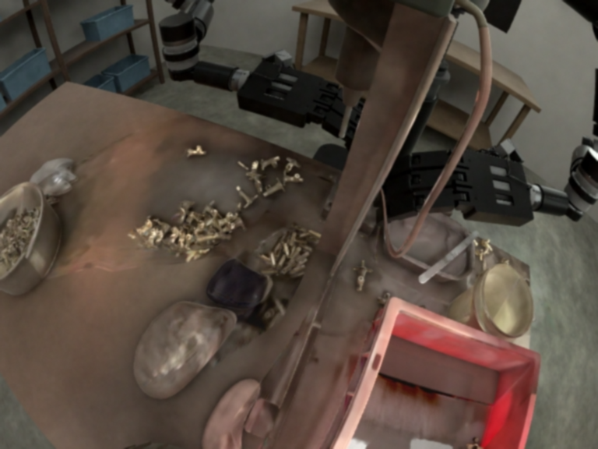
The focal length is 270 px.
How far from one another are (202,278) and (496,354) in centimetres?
48.9

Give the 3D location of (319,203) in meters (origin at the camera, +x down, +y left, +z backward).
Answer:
(-0.043, -0.042, -0.550)

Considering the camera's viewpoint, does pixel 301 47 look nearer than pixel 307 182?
No

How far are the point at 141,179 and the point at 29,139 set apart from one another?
627 mm

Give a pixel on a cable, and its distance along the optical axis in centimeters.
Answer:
(476,113), 19.6 centimeters

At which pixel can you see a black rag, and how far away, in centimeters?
(252, 287), 41.1 centimeters

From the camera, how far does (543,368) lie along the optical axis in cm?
108.4

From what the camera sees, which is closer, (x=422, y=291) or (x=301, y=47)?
(x=422, y=291)

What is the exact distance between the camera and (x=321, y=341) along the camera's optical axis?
1.321 feet

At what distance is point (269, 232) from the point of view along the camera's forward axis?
1.642 ft

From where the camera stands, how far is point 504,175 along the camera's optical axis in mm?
366

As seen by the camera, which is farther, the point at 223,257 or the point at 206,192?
the point at 206,192

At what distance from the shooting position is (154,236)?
0.460 m

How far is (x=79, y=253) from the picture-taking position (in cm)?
42.4

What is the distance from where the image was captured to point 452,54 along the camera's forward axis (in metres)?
1.384

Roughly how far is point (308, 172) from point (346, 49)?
1.136 ft

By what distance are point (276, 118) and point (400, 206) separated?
0.261m

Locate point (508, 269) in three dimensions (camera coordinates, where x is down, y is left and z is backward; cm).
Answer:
(7.7, -35.8, -37.1)

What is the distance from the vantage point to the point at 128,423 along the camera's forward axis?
285 millimetres
